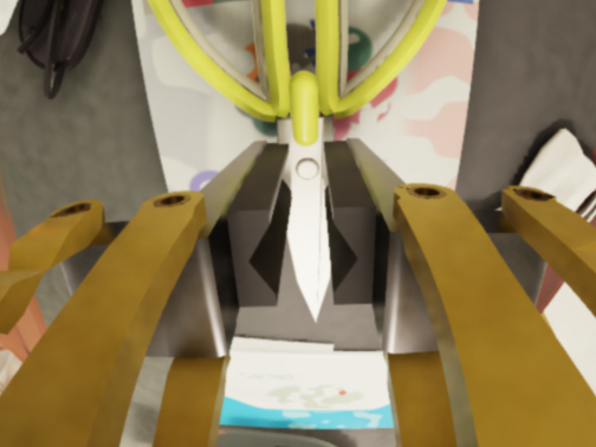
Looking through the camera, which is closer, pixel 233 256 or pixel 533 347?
pixel 533 347

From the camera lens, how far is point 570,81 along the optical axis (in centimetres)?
14.2

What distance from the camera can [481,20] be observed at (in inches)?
5.25

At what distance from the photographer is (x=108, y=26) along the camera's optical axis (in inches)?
5.49

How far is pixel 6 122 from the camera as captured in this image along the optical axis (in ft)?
0.527

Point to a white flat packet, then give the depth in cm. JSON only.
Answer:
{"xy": [302, 345], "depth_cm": 23.9}

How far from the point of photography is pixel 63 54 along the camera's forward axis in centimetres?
13.6

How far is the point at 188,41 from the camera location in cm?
10.9

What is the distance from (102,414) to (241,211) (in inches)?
1.99

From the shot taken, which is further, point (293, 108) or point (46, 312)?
point (46, 312)

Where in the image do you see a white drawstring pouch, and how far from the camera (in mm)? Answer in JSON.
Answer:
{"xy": [561, 179], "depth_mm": 158}

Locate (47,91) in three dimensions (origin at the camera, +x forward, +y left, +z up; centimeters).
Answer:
(13.6, 10.2, 5.6)

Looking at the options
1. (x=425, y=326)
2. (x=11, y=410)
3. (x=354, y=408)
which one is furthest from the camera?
(x=354, y=408)

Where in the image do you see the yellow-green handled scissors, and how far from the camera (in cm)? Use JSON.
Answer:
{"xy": [312, 267], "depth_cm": 15.7}

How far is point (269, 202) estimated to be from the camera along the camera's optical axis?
7.3 centimetres

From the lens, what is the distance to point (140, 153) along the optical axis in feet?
0.564

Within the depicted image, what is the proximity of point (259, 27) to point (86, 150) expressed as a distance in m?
0.110

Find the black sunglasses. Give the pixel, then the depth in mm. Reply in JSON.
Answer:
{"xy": [43, 20], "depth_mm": 124}

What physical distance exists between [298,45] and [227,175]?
6.8cm

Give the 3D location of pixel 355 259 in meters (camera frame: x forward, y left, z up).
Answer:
(0.074, -0.011, -0.007)

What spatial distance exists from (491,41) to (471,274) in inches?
5.67
